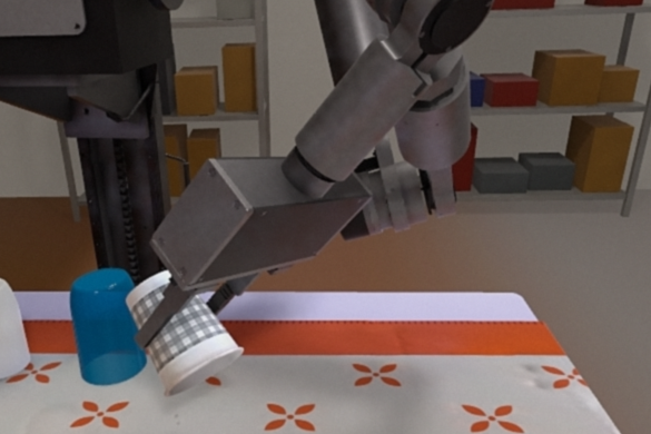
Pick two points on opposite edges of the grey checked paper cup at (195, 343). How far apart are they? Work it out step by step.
True span: about 6.4 cm
Edges: (158, 374), (220, 323)
Span in the image = sqrt((220 - 158)^2 + (374 - 323)^2) = 80 px
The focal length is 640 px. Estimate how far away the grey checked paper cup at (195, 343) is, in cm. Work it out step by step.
Distance = focal length * true span / span in the image = 640 * 6.4 / 80 = 51.2 cm
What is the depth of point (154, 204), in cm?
109.6
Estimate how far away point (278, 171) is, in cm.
42.6
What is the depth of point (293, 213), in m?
0.42
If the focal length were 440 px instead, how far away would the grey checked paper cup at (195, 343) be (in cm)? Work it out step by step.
Distance = focal length * true span / span in the image = 440 * 6.4 / 80 = 35.2 cm
